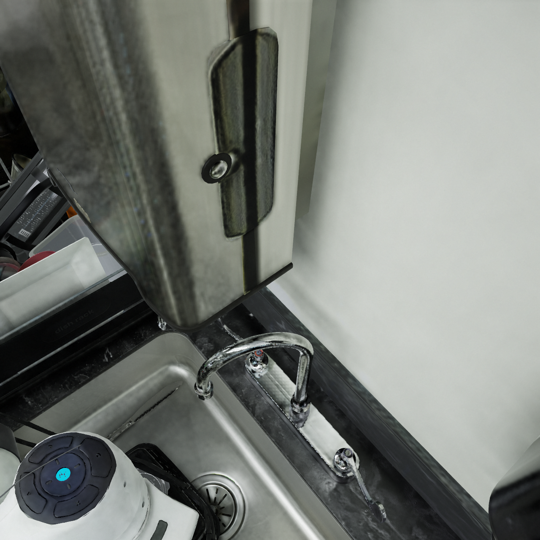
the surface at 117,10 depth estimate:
10.6 inches
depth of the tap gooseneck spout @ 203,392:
24.8 inches
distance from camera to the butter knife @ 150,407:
38.6 inches
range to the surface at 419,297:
20.8 inches
